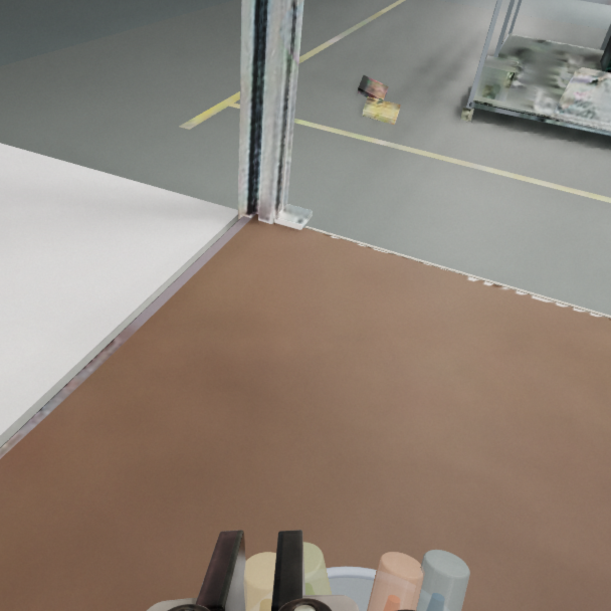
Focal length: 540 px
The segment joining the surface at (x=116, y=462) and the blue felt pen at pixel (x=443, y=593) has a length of 219 mm.
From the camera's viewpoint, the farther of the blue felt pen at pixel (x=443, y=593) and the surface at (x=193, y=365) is the surface at (x=193, y=365).
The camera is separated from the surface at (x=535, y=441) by 363 mm.
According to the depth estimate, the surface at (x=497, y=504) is 322 mm from the camera.
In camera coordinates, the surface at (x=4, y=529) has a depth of 280 mm.
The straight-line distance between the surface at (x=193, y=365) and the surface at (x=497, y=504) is 219 mm.
